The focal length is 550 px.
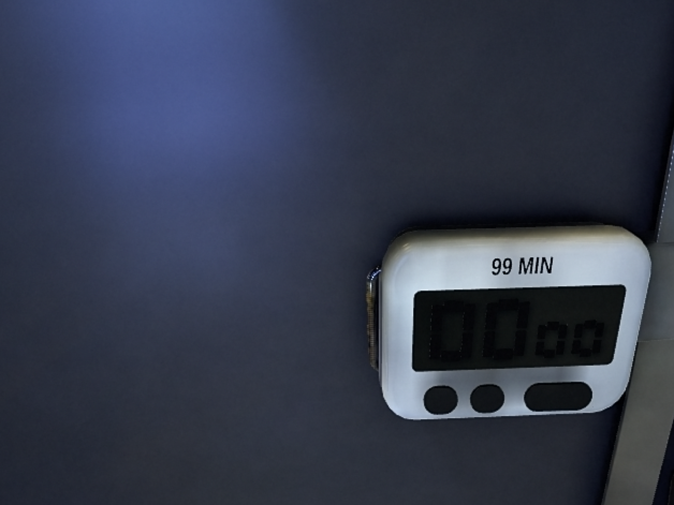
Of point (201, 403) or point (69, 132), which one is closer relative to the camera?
point (69, 132)

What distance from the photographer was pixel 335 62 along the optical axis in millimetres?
153

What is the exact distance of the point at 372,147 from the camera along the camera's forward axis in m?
0.16

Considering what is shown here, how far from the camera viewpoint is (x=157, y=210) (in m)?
0.17

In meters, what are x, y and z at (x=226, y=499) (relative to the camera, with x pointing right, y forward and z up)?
(-0.044, 0.221, -0.098)

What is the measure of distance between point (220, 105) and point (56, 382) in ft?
0.38

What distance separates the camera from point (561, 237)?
15.5cm

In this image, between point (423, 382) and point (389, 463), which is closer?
point (423, 382)

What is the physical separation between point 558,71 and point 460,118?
0.03 metres

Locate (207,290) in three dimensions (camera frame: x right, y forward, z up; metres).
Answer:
(-0.042, 0.181, -0.012)

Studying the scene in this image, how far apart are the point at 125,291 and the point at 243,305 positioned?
38 mm

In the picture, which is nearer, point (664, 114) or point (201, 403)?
point (664, 114)

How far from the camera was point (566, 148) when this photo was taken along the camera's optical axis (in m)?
0.17

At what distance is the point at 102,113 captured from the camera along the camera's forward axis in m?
0.16

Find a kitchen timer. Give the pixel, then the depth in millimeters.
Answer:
(548, 336), 165 millimeters

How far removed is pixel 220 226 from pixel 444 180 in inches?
2.80

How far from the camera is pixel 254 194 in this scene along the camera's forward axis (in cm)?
16.8

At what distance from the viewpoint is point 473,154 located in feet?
0.54
